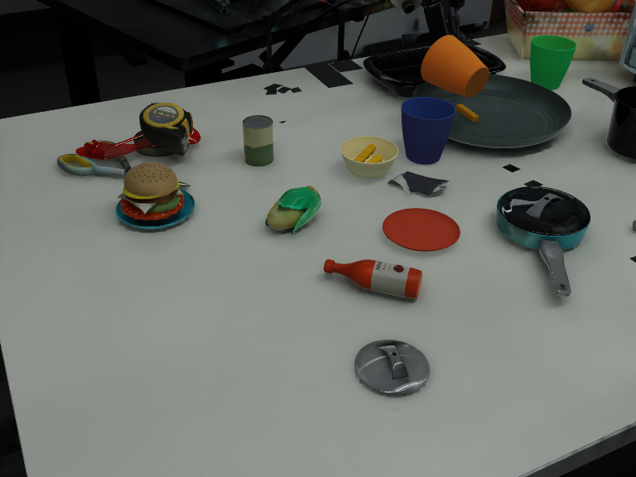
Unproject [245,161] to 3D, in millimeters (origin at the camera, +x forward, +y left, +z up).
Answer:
(1048, 106, 113)

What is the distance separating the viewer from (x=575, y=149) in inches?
43.40

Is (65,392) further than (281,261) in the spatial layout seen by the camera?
No

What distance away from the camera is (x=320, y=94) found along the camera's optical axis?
125.6cm

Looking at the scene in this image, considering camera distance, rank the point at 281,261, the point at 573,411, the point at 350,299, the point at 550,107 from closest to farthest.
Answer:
the point at 573,411 < the point at 350,299 < the point at 281,261 < the point at 550,107

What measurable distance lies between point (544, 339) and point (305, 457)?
0.290 meters

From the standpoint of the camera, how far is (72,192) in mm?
972

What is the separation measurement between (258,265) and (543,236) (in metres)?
0.341

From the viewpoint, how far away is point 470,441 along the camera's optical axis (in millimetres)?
636

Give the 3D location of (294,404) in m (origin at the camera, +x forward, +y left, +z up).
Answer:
(0.668, 0.022, -0.154)

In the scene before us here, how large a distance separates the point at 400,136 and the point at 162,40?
1.728 ft

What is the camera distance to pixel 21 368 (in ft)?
2.299

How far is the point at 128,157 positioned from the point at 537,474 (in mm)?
717

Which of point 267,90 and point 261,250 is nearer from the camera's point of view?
point 261,250

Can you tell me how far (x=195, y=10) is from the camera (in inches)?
57.68

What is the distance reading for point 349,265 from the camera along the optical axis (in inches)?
31.78

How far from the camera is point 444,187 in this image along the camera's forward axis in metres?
0.976

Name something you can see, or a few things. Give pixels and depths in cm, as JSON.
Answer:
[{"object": "blue cup", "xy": [428, 112], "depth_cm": 106.9}, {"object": "red plate", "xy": [399, 223], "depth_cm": 91.5}, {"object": "grey round lid", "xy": [397, 368], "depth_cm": 68.7}, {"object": "toy food", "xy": [137, 214], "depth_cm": 89.7}, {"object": "green yellow toy", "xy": [296, 212], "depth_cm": 88.6}, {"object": "scissors", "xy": [103, 170], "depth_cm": 100.3}]
